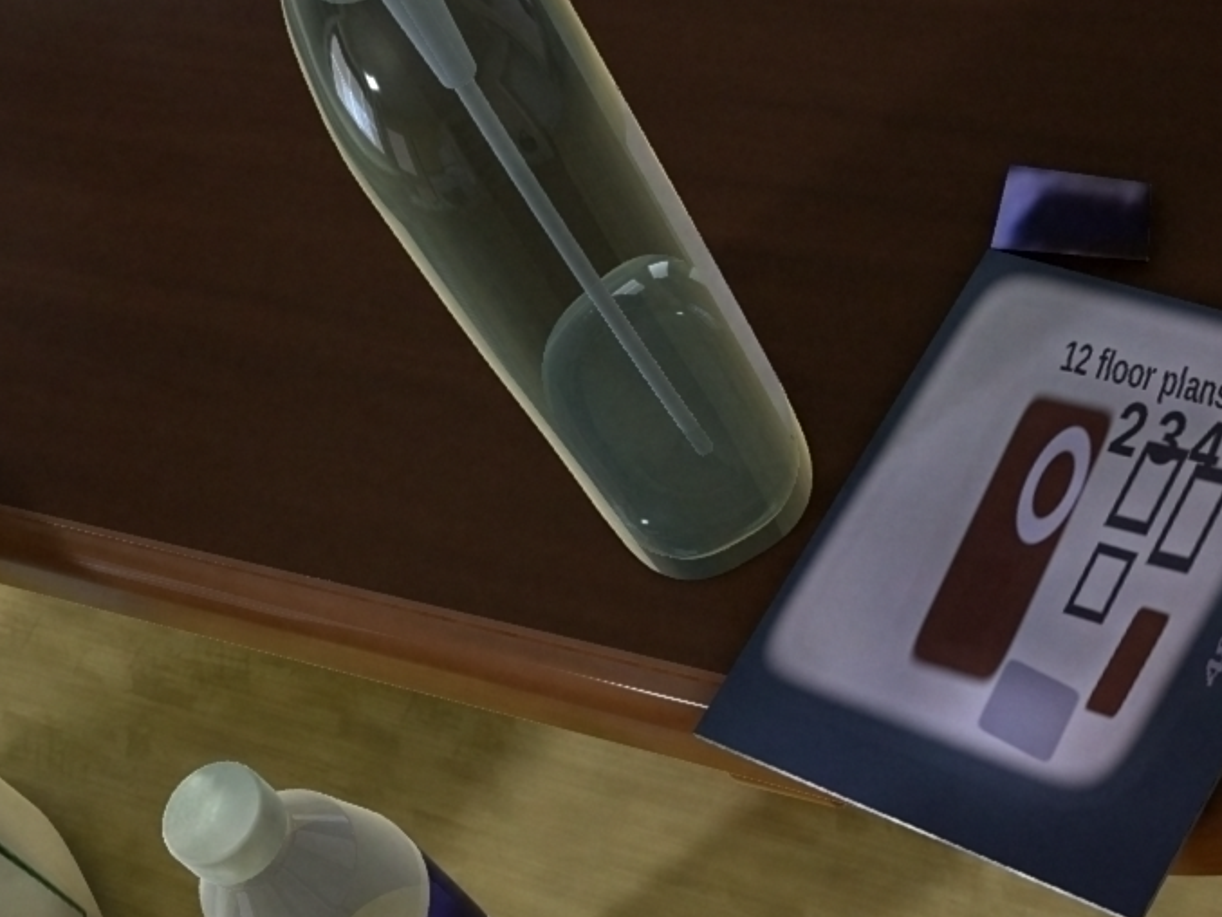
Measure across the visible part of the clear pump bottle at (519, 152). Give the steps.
Real size: about 6.1 cm
Opposite edges: (389, 226), (622, 95)
Size in pixels = sqrt((622 - 389)^2 + (226 - 95)^2) = 267 px
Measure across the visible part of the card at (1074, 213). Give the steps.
Real size: about 4.4 cm
Opposite edges: (1000, 207), (1149, 220)
Size in pixels = sqrt((1149 - 1000)^2 + (220 - 207)^2) = 150 px
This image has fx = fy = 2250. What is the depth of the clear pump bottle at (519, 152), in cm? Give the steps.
Depth = focal length * real size / size in pixels = 2250 * 6.1 / 267 = 51.4 cm
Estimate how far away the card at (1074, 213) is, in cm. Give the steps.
Depth = focal length * real size / size in pixels = 2250 * 4.4 / 150 = 66.0 cm
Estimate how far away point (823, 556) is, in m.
0.61
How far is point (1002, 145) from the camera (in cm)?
66.2
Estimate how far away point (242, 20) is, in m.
0.81
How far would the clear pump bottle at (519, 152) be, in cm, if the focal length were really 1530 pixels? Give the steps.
Depth = focal length * real size / size in pixels = 1530 * 6.1 / 267 = 35.0 cm
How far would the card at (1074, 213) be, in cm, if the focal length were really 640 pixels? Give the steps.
Depth = focal length * real size / size in pixels = 640 * 4.4 / 150 = 18.8 cm
